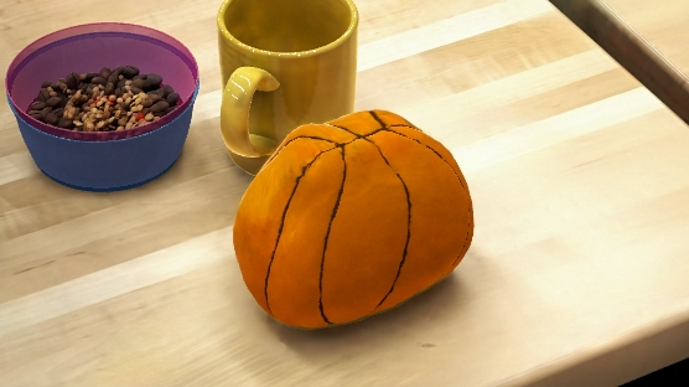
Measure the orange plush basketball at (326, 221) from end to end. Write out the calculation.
True span ≈ 14.0 cm
Edge pixels: (231, 246), (469, 186)
Span in pixels = √((469 − 231)² + (246 − 186)²) = 245 px
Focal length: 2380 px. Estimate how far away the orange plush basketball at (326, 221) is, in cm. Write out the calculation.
Depth = focal length × true span / span in pixels = 2380 × 14.0 / 245 = 136.0 cm
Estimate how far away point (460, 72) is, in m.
1.599
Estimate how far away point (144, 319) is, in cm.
138.6
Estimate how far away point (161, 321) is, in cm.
138.5
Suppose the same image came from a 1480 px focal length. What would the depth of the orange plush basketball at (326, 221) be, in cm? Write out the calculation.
Depth = focal length × true span / span in pixels = 1480 × 14.0 / 245 = 84.6 cm
